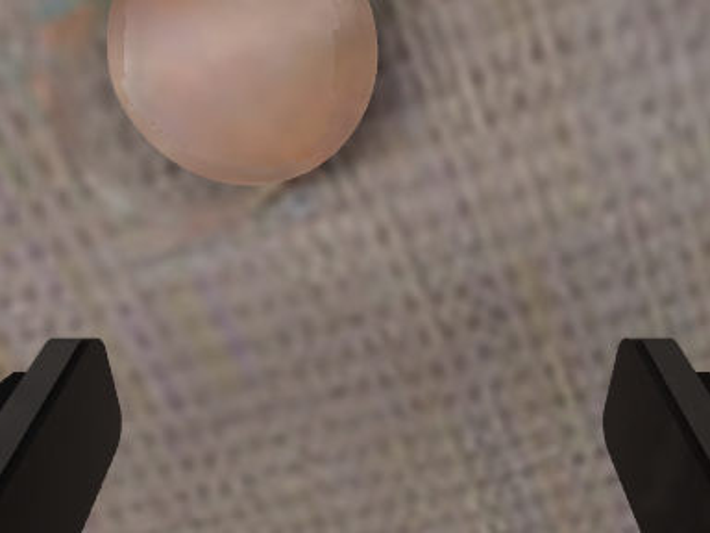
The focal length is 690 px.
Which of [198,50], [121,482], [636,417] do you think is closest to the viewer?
[636,417]

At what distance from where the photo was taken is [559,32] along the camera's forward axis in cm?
18.0

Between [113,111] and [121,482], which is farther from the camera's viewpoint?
[121,482]

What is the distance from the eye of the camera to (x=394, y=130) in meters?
0.190

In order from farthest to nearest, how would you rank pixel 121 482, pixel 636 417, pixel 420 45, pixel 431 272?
pixel 121 482 → pixel 431 272 → pixel 420 45 → pixel 636 417

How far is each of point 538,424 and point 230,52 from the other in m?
0.150

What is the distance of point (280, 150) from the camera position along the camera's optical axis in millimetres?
154

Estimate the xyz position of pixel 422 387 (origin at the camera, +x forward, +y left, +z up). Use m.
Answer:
(0.216, -0.021, -0.038)

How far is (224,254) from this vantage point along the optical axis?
0.203 meters

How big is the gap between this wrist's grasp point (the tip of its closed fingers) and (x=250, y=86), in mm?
62

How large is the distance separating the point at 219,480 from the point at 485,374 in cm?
9.4

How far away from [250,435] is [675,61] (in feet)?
0.547

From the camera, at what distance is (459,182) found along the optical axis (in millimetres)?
194

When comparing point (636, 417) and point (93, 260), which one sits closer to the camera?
point (636, 417)

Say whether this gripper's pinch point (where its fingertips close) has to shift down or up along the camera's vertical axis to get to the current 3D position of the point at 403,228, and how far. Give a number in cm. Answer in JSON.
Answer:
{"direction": "up", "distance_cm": 2.7}

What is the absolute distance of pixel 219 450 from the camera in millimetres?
225

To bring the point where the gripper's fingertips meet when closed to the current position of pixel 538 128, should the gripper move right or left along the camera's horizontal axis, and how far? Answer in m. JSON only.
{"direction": "right", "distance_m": 0.049}

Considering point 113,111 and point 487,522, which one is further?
point 487,522

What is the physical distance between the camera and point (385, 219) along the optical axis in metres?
0.198

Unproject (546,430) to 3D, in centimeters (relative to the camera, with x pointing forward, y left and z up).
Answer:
(22.0, -6.2, -5.3)

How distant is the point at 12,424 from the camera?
89 millimetres

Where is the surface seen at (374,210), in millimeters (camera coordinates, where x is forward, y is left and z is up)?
(197, -6, 16)

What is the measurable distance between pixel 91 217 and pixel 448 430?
12.7 centimetres

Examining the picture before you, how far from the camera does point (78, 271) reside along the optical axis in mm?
205

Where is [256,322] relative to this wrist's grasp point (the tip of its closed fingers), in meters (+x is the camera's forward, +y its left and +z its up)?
(0.094, 0.031, -0.001)

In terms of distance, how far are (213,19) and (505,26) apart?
0.269ft
